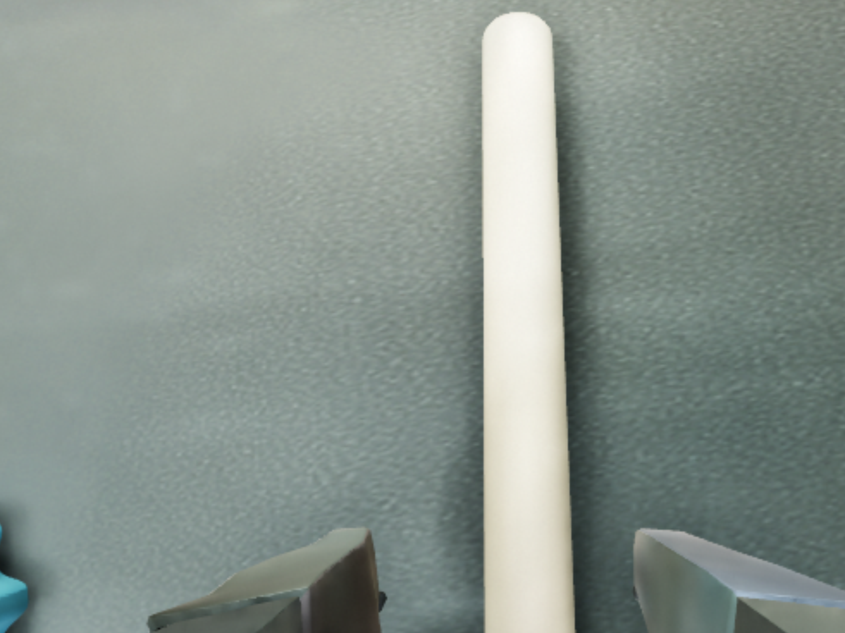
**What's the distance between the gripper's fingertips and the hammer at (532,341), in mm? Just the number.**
39

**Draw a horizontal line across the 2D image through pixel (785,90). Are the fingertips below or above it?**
below

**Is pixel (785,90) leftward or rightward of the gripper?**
right

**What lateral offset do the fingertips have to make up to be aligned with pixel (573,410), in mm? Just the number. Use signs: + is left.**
-14

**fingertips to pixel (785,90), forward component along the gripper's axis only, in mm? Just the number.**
39

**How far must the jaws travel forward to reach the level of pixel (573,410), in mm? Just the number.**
24

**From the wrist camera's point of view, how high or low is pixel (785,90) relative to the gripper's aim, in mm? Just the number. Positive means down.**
-95

